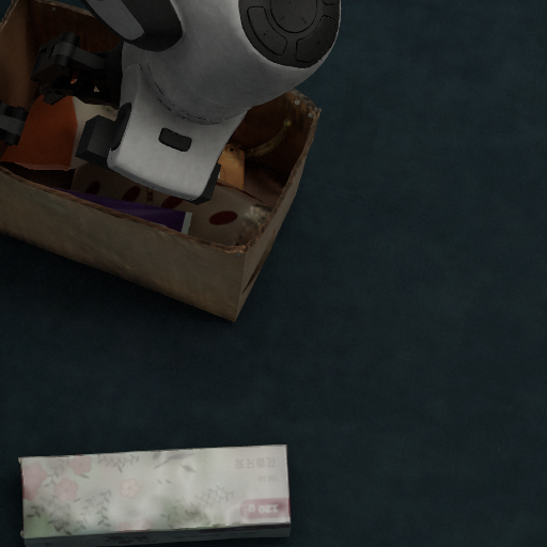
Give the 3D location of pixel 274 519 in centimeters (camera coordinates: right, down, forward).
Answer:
(0.0, 17.5, 141.3)

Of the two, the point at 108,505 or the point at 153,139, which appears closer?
the point at 153,139

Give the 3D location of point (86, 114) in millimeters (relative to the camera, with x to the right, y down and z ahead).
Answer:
(-142, -120, 1500)

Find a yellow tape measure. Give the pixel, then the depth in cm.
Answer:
(236, 154), 151.0 cm

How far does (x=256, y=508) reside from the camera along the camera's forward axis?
141.6 cm

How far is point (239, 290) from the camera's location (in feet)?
4.730

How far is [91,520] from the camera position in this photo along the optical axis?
141.1 cm

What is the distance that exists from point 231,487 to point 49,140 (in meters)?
0.299

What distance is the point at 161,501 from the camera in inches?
55.76

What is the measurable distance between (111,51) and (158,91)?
104mm

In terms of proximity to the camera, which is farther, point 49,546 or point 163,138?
point 49,546

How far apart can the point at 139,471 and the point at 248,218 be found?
204 millimetres

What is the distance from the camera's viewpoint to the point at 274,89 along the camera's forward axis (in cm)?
117.5

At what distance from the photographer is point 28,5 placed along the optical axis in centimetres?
143.8

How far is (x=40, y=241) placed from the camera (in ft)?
4.946

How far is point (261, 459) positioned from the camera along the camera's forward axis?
1.428m

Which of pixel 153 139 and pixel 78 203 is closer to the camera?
pixel 153 139

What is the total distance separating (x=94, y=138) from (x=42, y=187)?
0.114 meters
